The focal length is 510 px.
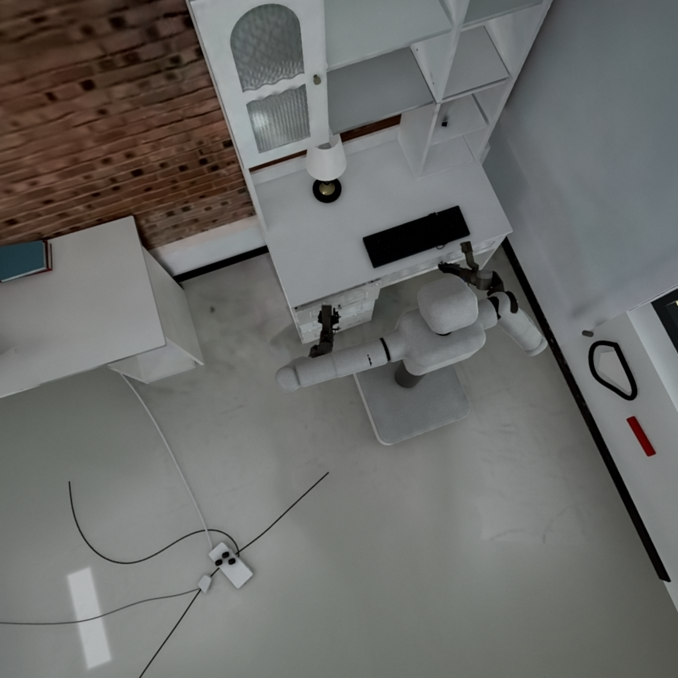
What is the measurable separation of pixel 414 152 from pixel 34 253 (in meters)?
1.66

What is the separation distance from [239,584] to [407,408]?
1.22 metres

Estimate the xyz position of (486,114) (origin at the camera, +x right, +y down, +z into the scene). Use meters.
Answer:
(0.594, -0.904, 2.063)

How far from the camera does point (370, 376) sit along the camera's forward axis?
2568 mm

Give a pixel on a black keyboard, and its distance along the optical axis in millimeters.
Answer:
(454,222), 2192 millimeters

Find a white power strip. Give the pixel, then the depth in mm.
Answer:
(242, 573), 2568 mm

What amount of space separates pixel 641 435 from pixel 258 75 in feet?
7.00

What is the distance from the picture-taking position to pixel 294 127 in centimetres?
160.9

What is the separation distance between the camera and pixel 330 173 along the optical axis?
200.0 cm

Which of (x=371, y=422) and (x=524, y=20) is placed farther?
(x=371, y=422)

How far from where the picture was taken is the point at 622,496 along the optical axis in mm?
2654

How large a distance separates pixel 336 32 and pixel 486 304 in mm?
937

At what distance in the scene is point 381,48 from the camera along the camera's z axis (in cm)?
145.0

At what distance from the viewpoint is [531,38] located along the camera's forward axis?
5.348ft

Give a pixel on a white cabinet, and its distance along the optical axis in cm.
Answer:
[257,81], 137.4 cm

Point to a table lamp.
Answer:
(326, 171)

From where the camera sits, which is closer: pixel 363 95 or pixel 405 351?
pixel 405 351

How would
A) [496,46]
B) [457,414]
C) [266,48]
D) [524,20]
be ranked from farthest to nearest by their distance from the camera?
1. [457,414]
2. [496,46]
3. [524,20]
4. [266,48]

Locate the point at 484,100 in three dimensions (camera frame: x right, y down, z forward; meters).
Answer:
(0.579, -0.948, 2.037)

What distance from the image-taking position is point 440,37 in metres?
1.58

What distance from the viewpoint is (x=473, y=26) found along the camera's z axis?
184.2 cm
